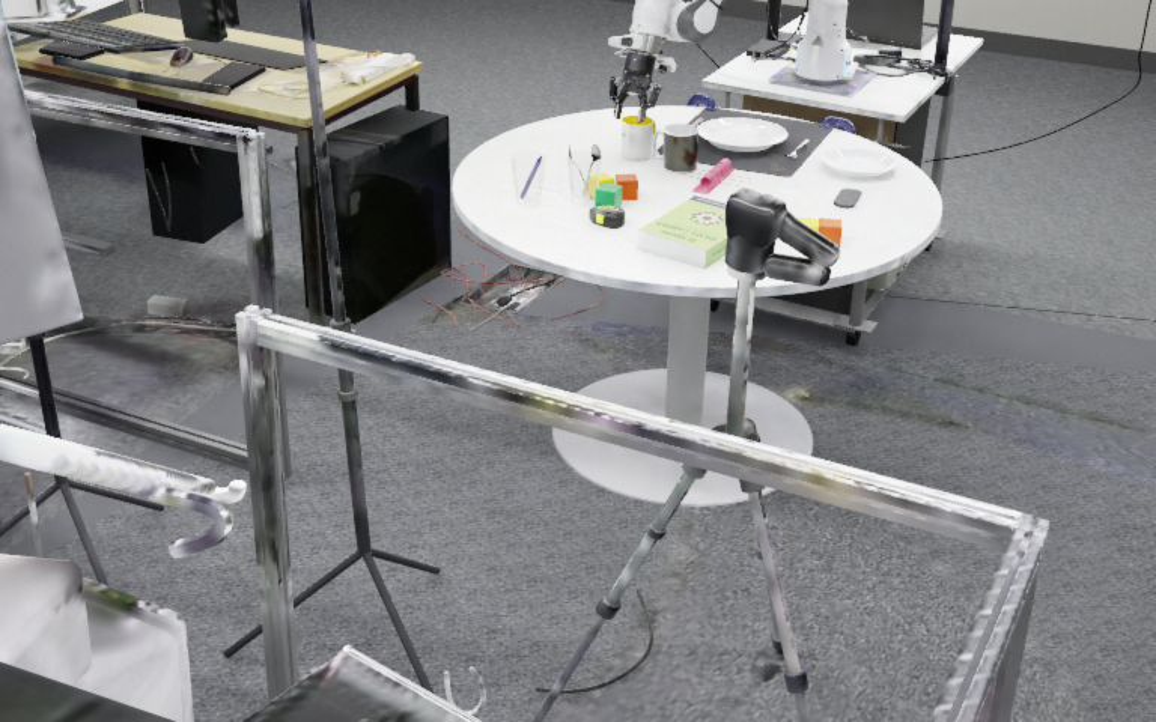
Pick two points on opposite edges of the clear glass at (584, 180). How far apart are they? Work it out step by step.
Physical span ≈ 13.6 cm
Edges: (584, 150), (584, 207)
Apparent span = 207 − 150 = 57 px
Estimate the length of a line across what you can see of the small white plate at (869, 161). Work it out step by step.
Physical span ≈ 18.6 cm
Edges: (823, 161), (896, 161)
Apparent span = 896 − 823 = 73 px
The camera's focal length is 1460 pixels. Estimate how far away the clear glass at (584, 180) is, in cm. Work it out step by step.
Depth = focal length × physical span / apparent span = 1460 × 13.6 / 57 = 348.4 cm
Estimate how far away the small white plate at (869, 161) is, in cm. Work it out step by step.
Depth = focal length × physical span / apparent span = 1460 × 18.6 / 73 = 372.0 cm
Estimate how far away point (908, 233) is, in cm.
333.7
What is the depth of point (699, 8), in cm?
362.0
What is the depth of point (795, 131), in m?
3.94
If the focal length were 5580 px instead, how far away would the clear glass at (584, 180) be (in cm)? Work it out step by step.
Depth = focal length × physical span / apparent span = 5580 × 13.6 / 57 = 1331.4 cm
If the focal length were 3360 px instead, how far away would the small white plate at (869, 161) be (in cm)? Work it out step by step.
Depth = focal length × physical span / apparent span = 3360 × 18.6 / 73 = 856.1 cm
